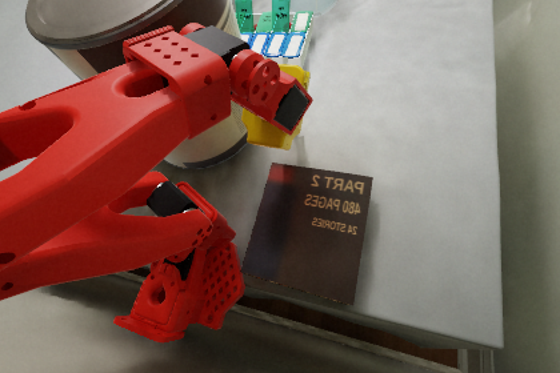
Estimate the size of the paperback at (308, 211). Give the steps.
Real size: about 12.6 cm
Opposite edges: (296, 289), (315, 167)
Size in the image = sqrt((315 - 296)^2 + (289 - 167)^2) = 123 px
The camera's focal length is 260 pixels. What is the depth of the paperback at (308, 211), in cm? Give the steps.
Depth = focal length * real size / size in the image = 260 * 12.6 / 123 = 26.6 cm
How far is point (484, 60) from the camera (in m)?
0.325
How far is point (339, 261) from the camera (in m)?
0.244
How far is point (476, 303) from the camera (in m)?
0.233
